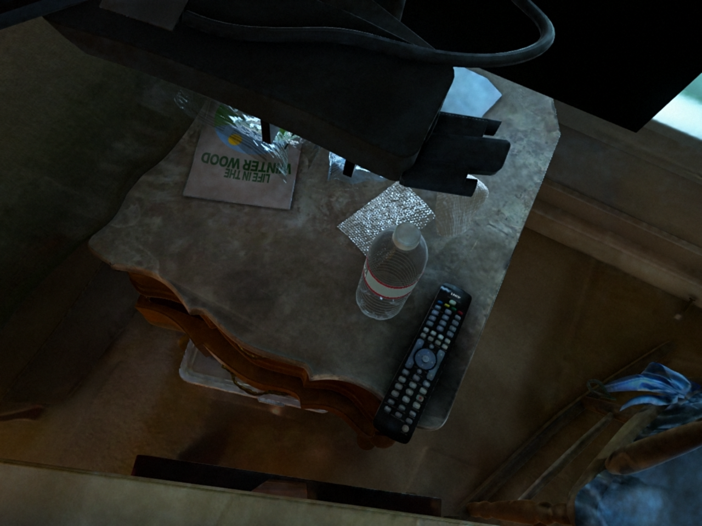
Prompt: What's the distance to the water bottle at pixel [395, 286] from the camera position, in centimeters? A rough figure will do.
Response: about 49 cm

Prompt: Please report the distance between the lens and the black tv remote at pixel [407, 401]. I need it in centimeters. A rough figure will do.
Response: about 56 cm

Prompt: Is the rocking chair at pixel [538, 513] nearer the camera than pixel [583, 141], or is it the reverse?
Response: the rocking chair at pixel [538, 513]

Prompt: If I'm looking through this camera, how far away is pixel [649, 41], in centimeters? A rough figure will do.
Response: about 53 cm

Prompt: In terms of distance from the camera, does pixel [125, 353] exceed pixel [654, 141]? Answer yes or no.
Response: yes

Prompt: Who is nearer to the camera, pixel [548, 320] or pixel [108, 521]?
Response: pixel [108, 521]

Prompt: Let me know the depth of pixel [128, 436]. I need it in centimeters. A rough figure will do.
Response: about 104 cm

